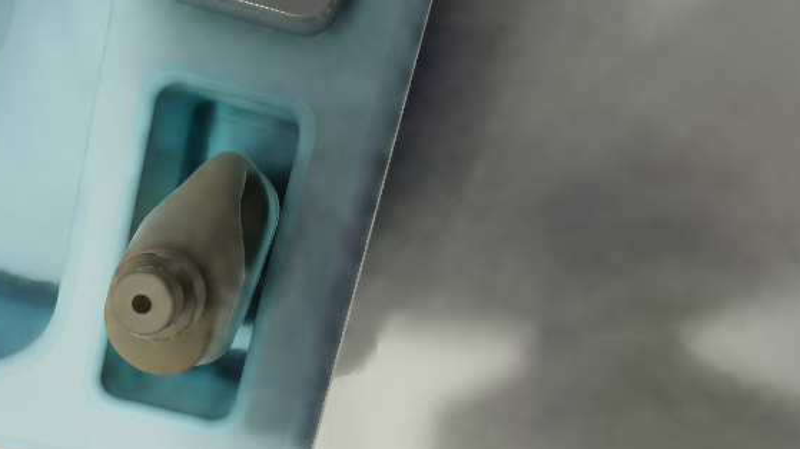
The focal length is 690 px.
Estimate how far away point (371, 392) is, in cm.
30.5
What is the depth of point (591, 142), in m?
0.282
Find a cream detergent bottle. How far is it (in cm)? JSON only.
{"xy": [181, 246], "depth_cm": 15.6}
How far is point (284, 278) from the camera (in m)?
0.195
